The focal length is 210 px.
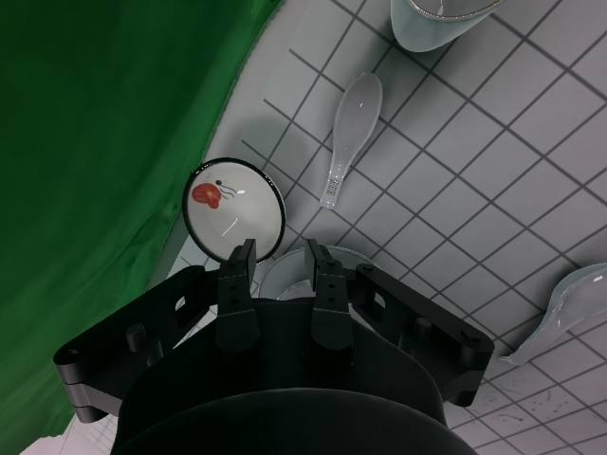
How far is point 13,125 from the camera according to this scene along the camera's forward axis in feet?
0.391

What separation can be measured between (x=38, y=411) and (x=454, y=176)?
0.891 metres

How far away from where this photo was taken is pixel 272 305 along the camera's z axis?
83 mm

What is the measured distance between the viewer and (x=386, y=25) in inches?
7.18

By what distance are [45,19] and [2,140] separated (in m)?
0.079

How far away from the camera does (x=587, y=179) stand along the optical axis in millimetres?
193

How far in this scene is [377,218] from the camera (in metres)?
0.230

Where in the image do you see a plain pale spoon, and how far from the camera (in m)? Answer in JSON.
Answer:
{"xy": [584, 295], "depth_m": 0.212}

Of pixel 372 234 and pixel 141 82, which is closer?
pixel 141 82

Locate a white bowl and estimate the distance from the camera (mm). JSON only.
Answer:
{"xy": [237, 191], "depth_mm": 239}

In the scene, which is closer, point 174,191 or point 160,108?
point 160,108

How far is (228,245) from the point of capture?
0.243 m

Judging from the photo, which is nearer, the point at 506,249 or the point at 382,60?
the point at 382,60

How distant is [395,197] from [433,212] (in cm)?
3.9

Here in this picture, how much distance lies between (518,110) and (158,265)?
0.439 m

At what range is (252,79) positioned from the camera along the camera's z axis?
21.1cm

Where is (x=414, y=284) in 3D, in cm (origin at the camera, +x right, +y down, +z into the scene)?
(12.0, 6.4, 24.5)

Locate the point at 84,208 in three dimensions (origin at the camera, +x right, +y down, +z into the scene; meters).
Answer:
(-0.219, -0.019, 0.194)

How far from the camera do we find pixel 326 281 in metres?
0.091
